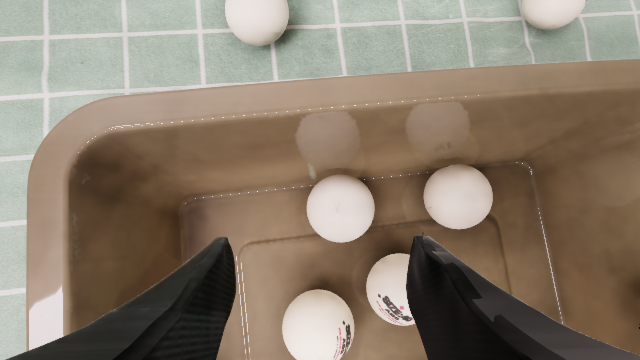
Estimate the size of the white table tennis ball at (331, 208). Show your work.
True size: about 3.9 cm
Endpoints: (307, 208), (375, 208)
Size in pixels = 375 - 307 = 68 px
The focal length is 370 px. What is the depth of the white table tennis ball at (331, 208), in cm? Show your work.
Depth = focal length * true size / size in pixels = 370 * 3.9 / 68 = 21.2 cm
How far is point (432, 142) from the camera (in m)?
0.208
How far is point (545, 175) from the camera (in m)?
0.252
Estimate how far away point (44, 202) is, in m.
0.138
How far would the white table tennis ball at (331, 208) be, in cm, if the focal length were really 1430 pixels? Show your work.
Depth = focal length * true size / size in pixels = 1430 * 3.9 / 68 = 82.0 cm
